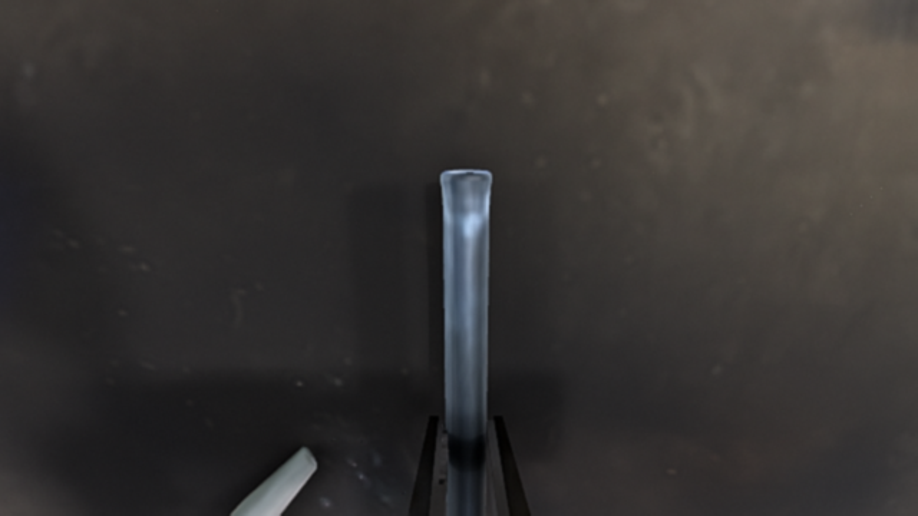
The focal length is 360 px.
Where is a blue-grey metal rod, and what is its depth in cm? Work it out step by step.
Location: (458, 320)
Endpoints: (444, 343), (487, 343)
Apparent size = 487 - 444 = 43 px
Actual size: about 1.4 cm
Distance = focal length * actual size / apparent size = 360 * 1.4 / 43 = 11.7 cm
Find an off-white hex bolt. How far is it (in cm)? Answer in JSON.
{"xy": [258, 500], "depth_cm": 16.0}
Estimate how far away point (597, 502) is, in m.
0.174
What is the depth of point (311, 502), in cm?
17.6
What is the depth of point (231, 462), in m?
0.172
